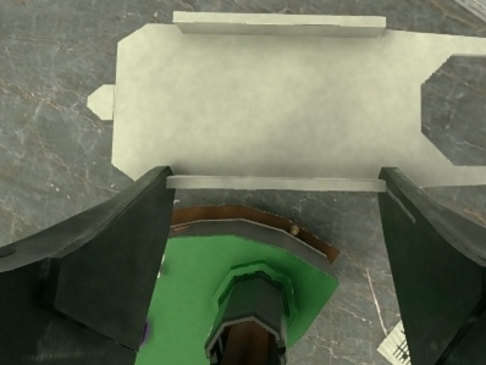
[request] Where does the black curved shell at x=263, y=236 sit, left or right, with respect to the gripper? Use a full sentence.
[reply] To line up with the black curved shell at x=263, y=236, the gripper must shift left.
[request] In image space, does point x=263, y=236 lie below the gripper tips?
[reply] Yes.
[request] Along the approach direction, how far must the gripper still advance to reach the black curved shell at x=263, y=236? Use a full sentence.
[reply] Projected onto the approach axis, the distance from the fingertips to the black curved shell at x=263, y=236 comes to 5.4 centimetres.
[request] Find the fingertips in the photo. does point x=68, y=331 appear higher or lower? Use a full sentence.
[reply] In the photo, point x=68, y=331 appears lower than the fingertips.
